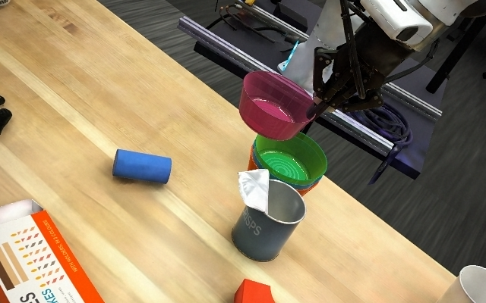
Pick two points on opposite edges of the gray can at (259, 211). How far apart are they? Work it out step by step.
Real span: about 11.0 cm
Opposite edges: (235, 246), (281, 181)
Span in pixels = sqrt((281 - 235)^2 + (246 - 181)^2) = 80 px
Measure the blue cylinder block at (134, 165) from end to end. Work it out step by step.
Real span: about 7.9 cm
Opposite edges: (114, 162), (170, 171)
Span in pixels = sqrt((170 - 114)^2 + (171 - 162)^2) = 57 px
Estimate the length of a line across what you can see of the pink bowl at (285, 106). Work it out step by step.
Real span: about 10.4 cm
Opposite edges: (241, 90), (307, 123)
Span in pixels = sqrt((307 - 241)^2 + (123 - 90)^2) = 74 px
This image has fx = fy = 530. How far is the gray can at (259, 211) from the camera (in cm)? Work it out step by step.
Distance from the camera = focal length * real span / span in pixels = 530 * 11.0 / 80 = 72.9 cm
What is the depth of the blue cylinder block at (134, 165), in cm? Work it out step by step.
Distance from the camera = focal length * real span / span in pixels = 530 * 7.9 / 57 = 73.5 cm
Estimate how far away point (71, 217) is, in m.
0.666
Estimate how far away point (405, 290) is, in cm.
78.6
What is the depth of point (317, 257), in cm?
76.9
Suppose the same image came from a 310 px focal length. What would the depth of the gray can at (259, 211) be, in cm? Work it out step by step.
Distance from the camera = focal length * real span / span in pixels = 310 * 11.0 / 80 = 42.6 cm
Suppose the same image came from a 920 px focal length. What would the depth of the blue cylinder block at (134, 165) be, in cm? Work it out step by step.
Distance from the camera = focal length * real span / span in pixels = 920 * 7.9 / 57 = 127.5 cm
